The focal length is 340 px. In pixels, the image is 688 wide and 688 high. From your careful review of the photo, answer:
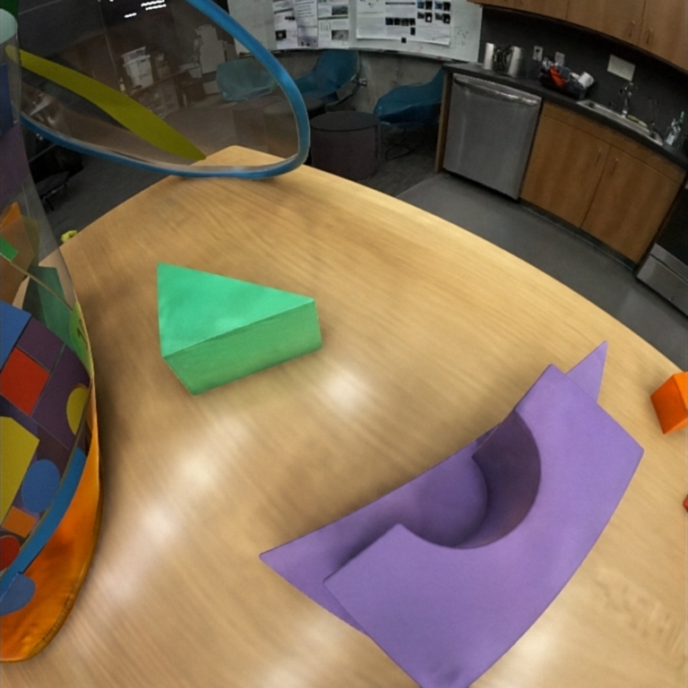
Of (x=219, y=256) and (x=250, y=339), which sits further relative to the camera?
(x=219, y=256)

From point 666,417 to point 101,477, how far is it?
0.306 meters

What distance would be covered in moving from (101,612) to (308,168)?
1.234ft

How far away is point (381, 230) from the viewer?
0.238 meters

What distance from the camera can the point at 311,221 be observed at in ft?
0.817

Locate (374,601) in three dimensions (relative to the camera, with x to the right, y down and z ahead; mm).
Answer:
(6, 47, 50)

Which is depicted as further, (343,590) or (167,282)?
(167,282)

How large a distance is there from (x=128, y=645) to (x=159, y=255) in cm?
26.0

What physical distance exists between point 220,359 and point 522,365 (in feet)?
0.503

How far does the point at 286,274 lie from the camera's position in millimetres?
214

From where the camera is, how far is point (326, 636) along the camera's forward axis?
0.320 ft

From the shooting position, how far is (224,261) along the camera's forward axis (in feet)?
0.745

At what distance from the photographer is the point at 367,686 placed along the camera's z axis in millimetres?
83

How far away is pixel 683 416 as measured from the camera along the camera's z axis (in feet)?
0.382

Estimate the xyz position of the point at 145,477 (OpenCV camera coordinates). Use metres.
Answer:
(-0.096, 0.065, 0.137)

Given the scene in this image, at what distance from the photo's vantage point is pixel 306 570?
8.4 cm

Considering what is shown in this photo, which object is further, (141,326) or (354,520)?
(141,326)
